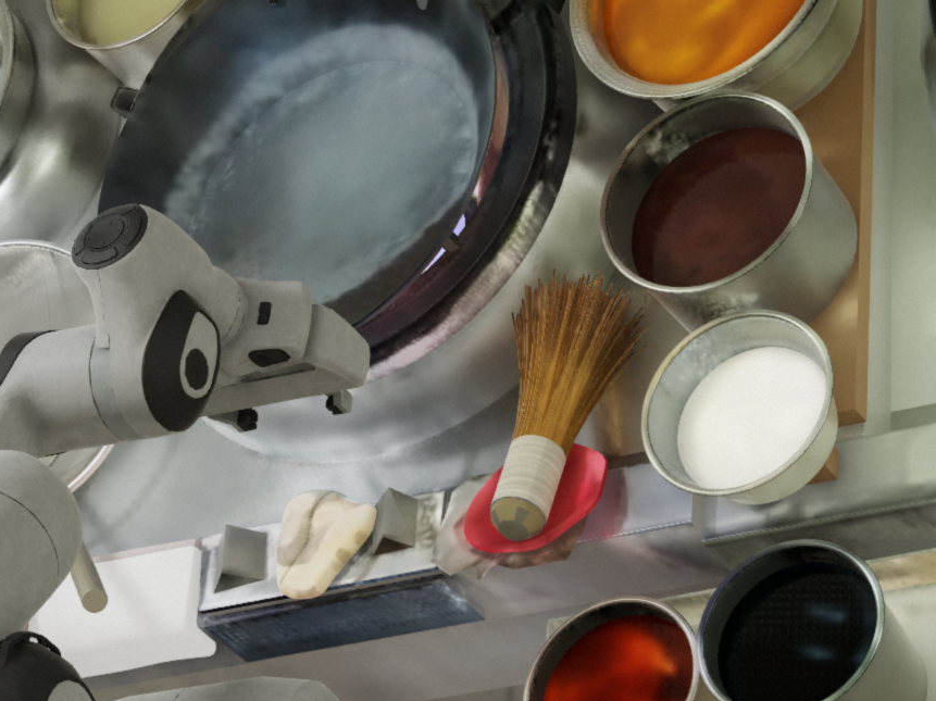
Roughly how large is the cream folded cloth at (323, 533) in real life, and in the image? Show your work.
True span ≈ 10.2 cm
Edge pixels: (302, 598), (337, 492)
Span in pixels = √((337 − 302)² + (598 − 492)²) = 112 px
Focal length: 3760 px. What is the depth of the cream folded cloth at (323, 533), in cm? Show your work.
Distance = focal length × true span / span in pixels = 3760 × 10.2 / 112 = 342.4 cm
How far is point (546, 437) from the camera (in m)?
3.240
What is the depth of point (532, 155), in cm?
339.0
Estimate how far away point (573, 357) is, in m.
3.281
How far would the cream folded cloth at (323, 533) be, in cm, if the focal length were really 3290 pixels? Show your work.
Distance = focal length × true span / span in pixels = 3290 × 10.2 / 112 = 299.6 cm
